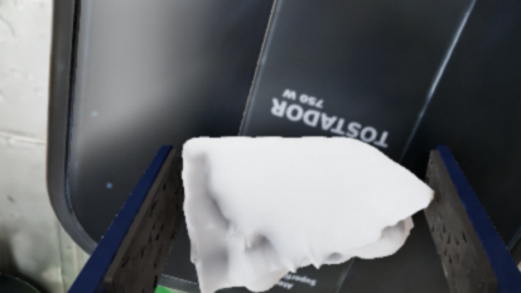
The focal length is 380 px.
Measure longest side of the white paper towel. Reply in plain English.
Approximately 75 mm.
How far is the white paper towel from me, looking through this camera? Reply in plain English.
About 131 mm from the camera.
